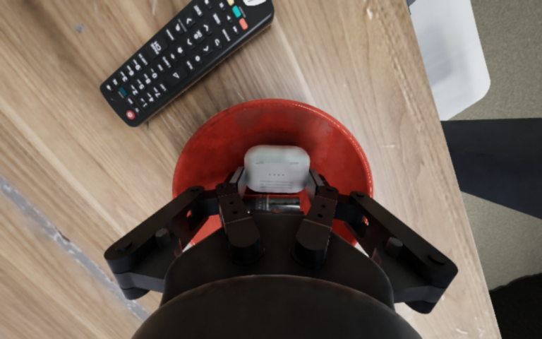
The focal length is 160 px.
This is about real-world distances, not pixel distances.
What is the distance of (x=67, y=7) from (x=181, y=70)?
0.12 metres

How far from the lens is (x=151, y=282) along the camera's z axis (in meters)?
0.06

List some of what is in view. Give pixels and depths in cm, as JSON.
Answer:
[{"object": "black tv remote", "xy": [159, 69], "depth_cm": 14.0}, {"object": "white earbud case", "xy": [270, 171], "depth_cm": 14.2}]

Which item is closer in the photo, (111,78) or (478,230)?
(111,78)

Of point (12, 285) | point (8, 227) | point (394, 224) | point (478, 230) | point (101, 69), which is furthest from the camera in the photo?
point (478, 230)

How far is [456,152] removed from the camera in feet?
1.30

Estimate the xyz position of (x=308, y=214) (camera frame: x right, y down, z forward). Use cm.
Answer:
(1.9, 2.2, 7.9)

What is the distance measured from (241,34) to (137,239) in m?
0.15

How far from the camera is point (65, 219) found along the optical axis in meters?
0.20

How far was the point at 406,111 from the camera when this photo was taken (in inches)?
6.42

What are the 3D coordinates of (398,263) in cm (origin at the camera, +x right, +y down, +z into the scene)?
(5.5, 4.0, 6.9)

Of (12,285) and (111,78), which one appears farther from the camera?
(12,285)

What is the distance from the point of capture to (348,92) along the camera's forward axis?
15.9 cm

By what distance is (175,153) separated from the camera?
0.18 meters

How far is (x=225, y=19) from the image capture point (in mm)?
127

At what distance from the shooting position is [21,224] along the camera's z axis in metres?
0.21

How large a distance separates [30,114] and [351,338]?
1.037ft

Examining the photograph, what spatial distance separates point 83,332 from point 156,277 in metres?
0.40
